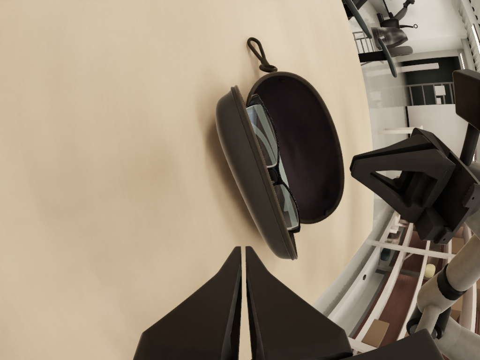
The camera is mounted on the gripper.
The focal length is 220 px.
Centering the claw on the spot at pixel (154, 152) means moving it 6.4cm to the left and 4.3cm up.
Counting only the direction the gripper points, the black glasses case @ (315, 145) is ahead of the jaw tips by 12.9cm.
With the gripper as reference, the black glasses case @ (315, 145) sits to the right.
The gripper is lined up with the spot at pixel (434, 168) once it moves 14.5cm to the right and 4.4cm up.
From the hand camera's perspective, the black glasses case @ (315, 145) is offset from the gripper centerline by 3.2cm up.
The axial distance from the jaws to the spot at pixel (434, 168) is 2.3cm.
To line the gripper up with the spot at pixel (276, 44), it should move 4.2cm to the right and 14.8cm up.
